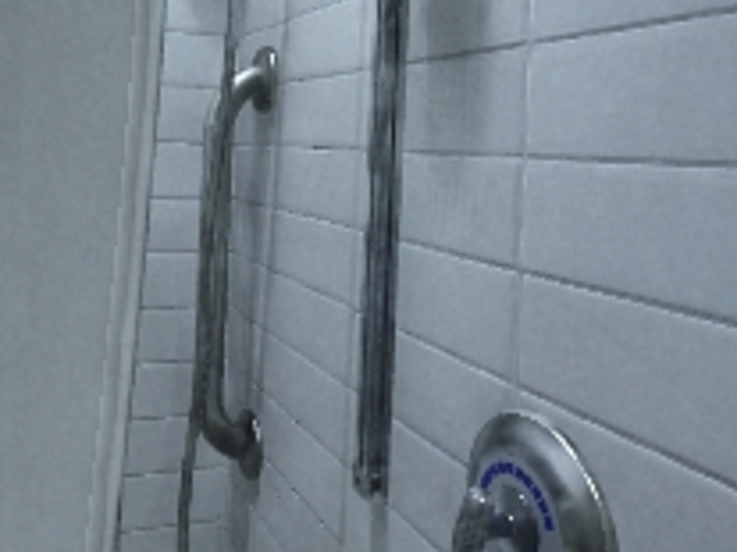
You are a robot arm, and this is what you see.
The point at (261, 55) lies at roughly 0.905 m from the camera.
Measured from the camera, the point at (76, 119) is 0.106 m away.
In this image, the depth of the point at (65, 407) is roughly 0.107 m.
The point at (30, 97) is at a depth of 0.131 m.
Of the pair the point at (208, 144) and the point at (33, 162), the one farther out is the point at (208, 144).
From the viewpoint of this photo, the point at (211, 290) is 0.919 m away.
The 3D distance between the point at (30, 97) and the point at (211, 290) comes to 0.802 m.
